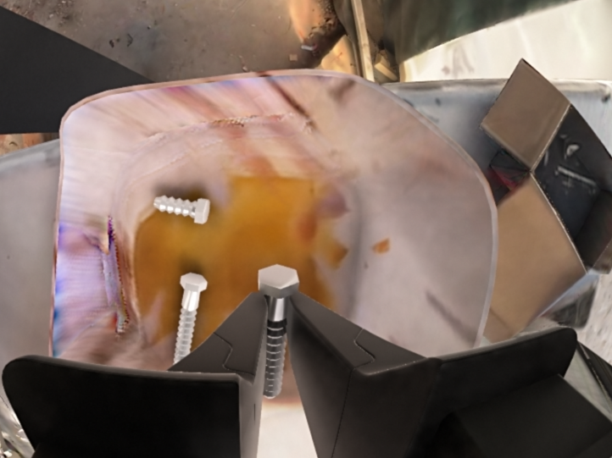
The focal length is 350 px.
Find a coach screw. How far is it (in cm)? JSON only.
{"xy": [196, 282], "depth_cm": 14.4}
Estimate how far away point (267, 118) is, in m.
0.138
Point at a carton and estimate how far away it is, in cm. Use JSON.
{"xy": [542, 213], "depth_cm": 12.8}
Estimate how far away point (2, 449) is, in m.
0.156
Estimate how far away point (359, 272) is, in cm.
15.3
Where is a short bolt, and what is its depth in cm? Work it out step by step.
Location: (197, 209)
Edges: (155, 206), (209, 211)
Size in pixels = √((209 − 155)² + (211 − 206)²) = 54 px
True size ≈ 2.3 cm
Distance from the camera = focal length × true size / size in pixels = 350 × 2.3 / 54 = 14.9 cm
